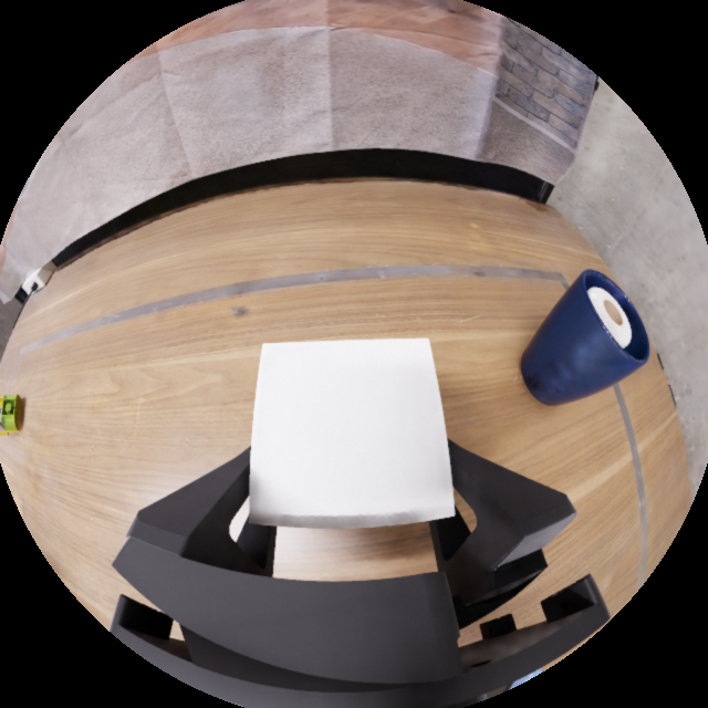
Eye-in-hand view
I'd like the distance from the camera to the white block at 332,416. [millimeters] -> About 80 mm from the camera.
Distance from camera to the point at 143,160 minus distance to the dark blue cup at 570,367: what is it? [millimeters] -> Something like 84 mm.
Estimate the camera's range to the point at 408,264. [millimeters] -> Somewhere near 262 mm.
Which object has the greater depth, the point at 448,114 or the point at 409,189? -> The point at 409,189 sits farther back.
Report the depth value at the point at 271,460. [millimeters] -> Around 72 mm.
